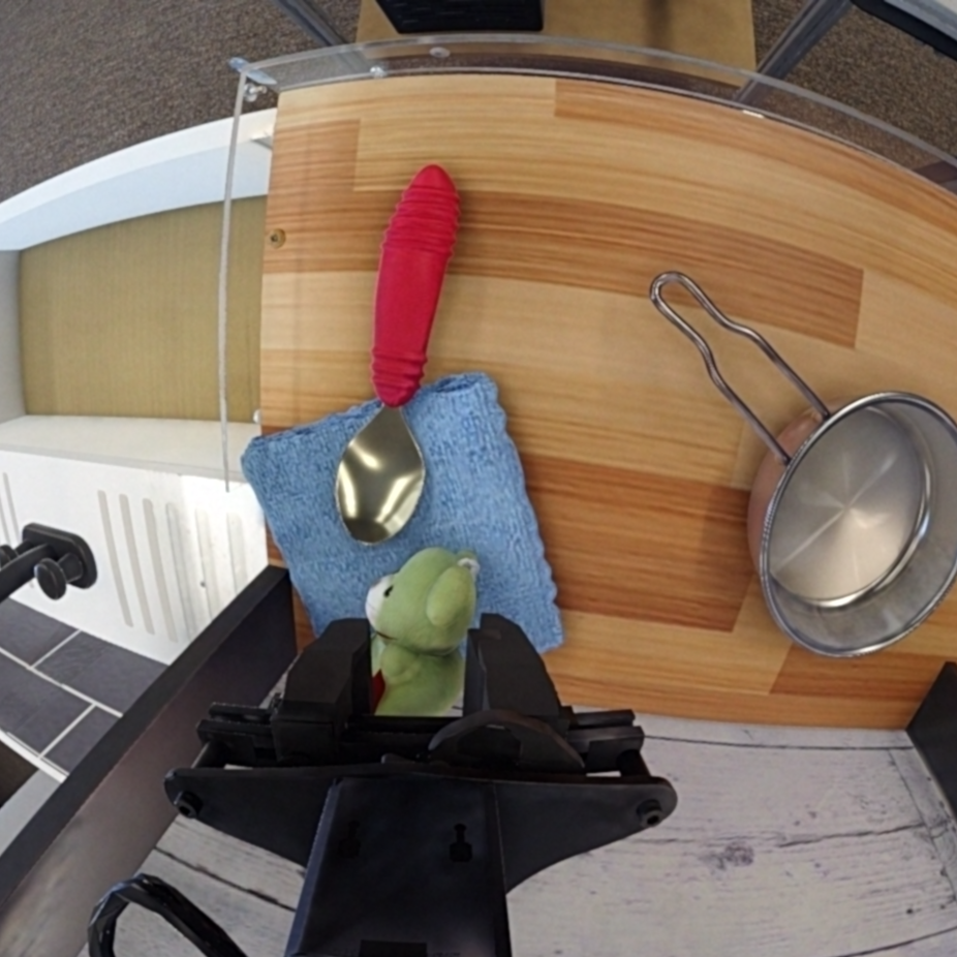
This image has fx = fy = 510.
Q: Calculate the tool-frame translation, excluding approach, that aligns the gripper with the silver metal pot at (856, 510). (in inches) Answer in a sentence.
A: Aligning the claw with the silver metal pot at (856, 510) in the tool frame takes 6.4 in right and 1.6 in up.
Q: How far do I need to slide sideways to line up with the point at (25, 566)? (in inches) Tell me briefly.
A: About 9.1 in left.
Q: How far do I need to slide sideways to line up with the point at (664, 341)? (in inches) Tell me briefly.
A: About 3.1 in right.
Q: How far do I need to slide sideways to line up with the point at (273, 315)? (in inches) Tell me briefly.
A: About 2.3 in left.
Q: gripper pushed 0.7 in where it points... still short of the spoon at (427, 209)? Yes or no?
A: yes
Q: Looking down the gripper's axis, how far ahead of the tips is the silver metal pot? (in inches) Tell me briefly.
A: 0.7 in forward.
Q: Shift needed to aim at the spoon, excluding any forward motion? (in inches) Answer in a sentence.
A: Move the gripper 0.1 in right and 5.3 in up.
